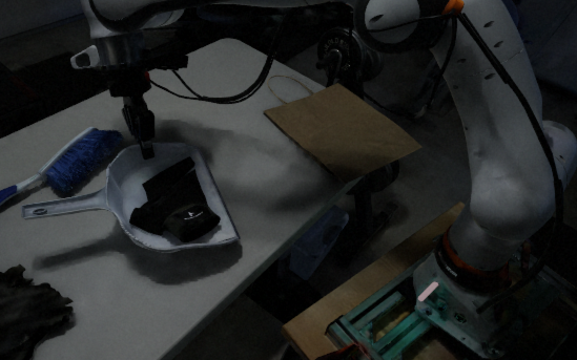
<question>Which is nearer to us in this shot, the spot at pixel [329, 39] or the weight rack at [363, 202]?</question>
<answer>The spot at pixel [329, 39].</answer>
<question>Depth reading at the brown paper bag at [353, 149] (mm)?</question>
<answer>1052 millimeters.</answer>
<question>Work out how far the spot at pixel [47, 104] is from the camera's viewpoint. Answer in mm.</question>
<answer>2336 millimeters.</answer>
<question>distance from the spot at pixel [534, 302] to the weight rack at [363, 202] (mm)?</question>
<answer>903 millimeters.</answer>
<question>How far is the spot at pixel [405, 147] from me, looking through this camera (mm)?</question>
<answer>1077 millimeters.</answer>
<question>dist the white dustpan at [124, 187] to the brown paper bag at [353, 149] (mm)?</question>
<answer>508 millimeters.</answer>
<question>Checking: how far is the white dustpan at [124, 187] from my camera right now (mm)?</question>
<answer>841 millimeters.</answer>
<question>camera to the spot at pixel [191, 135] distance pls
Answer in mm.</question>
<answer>1034 millimeters.</answer>
